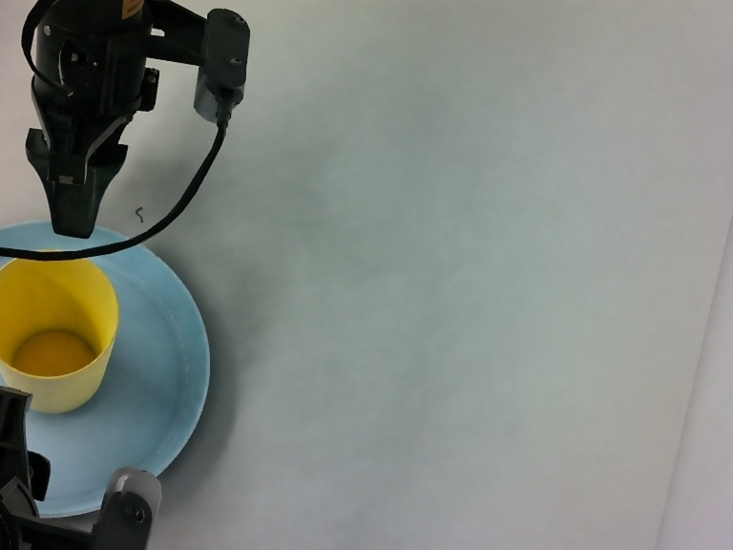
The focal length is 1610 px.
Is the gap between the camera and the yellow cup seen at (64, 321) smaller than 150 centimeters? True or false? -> True.
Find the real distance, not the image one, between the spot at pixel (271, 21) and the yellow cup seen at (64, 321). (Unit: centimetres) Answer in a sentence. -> The estimated distance from the yellow cup seen at (64, 321) to the spot at pixel (271, 21) is 25.9 centimeters.
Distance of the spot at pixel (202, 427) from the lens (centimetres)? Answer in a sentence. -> The range from the camera to the spot at pixel (202, 427) is 94.2 centimeters.
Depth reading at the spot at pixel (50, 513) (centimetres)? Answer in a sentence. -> In camera coordinates, the spot at pixel (50, 513) has a depth of 88.6 centimeters.
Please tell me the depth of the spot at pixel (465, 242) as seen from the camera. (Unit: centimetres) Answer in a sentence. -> From where the picture was taken, the spot at pixel (465, 242) is about 101.9 centimeters away.
